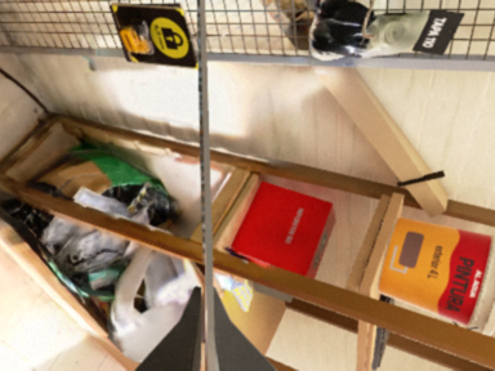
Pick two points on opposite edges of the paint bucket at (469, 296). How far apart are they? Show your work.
True span ≈ 17.9 cm
Opposite edges: (436, 314), (457, 229)
Span in pixels = √((457 − 436)² + (314 − 229)²) = 88 px
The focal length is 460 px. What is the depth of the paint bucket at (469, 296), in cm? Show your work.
Distance = focal length × true span / span in pixels = 460 × 17.9 / 88 = 93.6 cm
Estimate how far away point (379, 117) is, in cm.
91.5
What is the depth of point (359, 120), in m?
0.931
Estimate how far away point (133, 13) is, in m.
0.882
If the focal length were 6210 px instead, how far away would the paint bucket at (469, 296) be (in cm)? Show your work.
Distance = focal length × true span / span in pixels = 6210 × 17.9 / 88 = 1263.2 cm
